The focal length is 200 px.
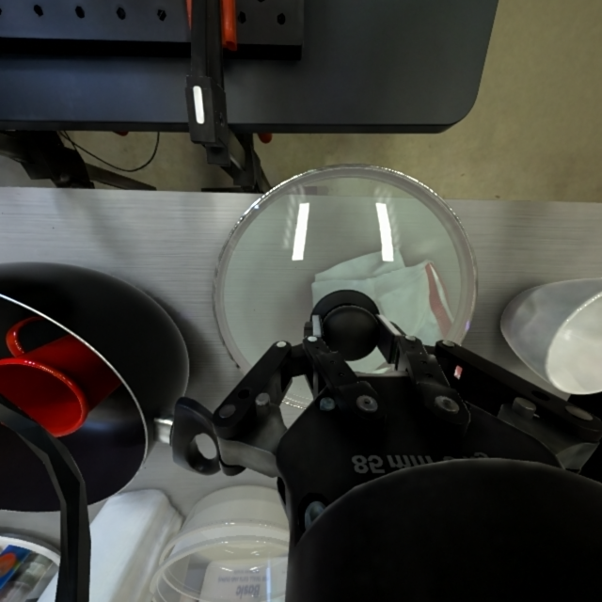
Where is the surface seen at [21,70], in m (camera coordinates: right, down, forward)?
(-0.201, -0.166, 0.143)

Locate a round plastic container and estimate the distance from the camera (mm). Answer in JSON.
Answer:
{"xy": [245, 503], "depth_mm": 325}

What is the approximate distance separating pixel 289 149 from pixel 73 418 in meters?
1.16

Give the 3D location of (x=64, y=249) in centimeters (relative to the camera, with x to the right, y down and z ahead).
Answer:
(-26.3, -5.7, 22.1)

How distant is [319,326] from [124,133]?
0.40 m

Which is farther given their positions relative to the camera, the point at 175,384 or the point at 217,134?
the point at 175,384

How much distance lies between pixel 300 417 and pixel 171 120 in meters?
0.22

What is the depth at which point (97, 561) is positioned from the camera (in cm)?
27.5

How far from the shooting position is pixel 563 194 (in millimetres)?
1087

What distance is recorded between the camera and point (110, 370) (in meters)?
0.22

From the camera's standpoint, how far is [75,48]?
13.6 centimetres

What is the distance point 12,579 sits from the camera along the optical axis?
36.4 centimetres

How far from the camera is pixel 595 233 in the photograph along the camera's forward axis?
0.790 ft

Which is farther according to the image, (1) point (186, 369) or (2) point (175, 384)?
(1) point (186, 369)

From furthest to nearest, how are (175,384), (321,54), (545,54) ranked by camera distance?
1. (545,54)
2. (175,384)
3. (321,54)

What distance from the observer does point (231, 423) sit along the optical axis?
68mm

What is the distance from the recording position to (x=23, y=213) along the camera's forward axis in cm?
20.8

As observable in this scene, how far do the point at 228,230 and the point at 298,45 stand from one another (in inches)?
5.96
